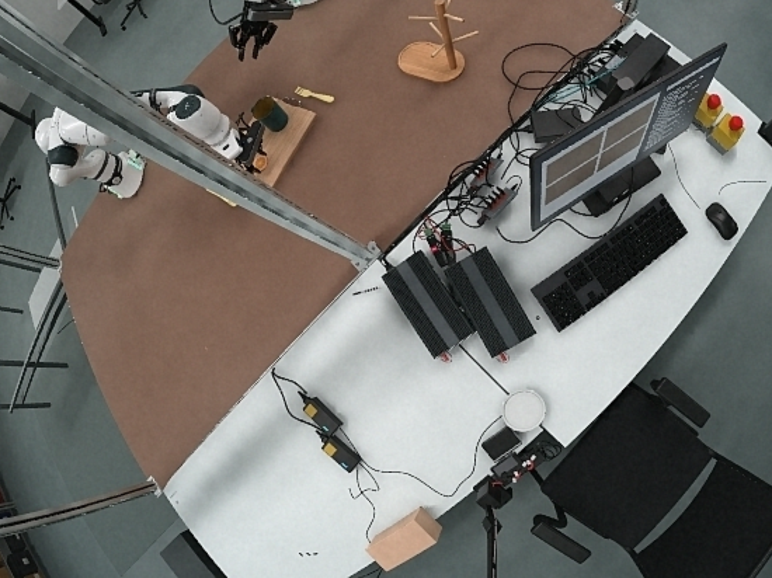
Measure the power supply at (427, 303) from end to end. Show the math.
Actual size ≈ 24.3 cm
Opposite edges: (400, 262), (456, 345)
Size in pixels = sqrt((456 - 400)^2 + (345 - 262)^2) = 100 px
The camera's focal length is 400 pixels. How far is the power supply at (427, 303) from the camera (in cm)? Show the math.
Distance from the camera = focal length * actual size / size in pixels = 400 * 24.3 / 100 = 97.2 cm
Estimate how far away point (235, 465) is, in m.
0.982
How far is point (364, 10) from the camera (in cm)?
125.5
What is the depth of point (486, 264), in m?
0.948
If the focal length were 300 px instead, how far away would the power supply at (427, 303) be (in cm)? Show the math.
Distance from the camera = focal length * actual size / size in pixels = 300 * 24.3 / 100 = 72.9 cm
